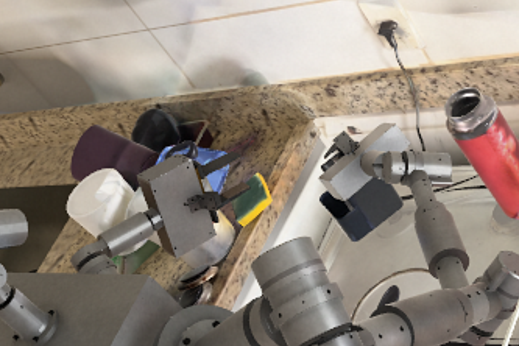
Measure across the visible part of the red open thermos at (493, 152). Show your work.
Physical size ≈ 8.6 cm
Edges: (472, 166), (517, 139)
Apparent size = √((517 − 472)² + (166 − 139)²) = 52 px
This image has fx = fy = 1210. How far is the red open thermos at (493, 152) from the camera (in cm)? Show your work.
Depth = focal length × physical size / apparent size = 1210 × 8.6 / 52 = 200.1 cm
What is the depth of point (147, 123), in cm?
262.2
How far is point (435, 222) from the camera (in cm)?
173.8
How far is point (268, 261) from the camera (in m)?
1.295
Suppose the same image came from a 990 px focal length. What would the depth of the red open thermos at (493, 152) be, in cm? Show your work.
Depth = focal length × physical size / apparent size = 990 × 8.6 / 52 = 163.7 cm
